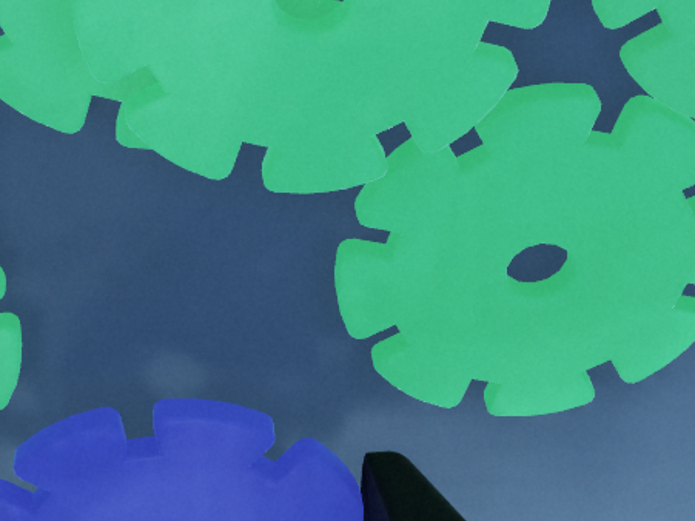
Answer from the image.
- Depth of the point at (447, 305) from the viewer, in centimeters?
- Estimated at 11.7 cm.
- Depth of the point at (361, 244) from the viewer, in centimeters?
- Estimated at 11.3 cm.
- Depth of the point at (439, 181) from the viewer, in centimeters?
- Estimated at 10.9 cm.
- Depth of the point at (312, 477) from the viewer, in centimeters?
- Estimated at 10.7 cm.
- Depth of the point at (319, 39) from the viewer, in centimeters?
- Estimated at 9.7 cm.
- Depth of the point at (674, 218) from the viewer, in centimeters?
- Estimated at 11.4 cm.
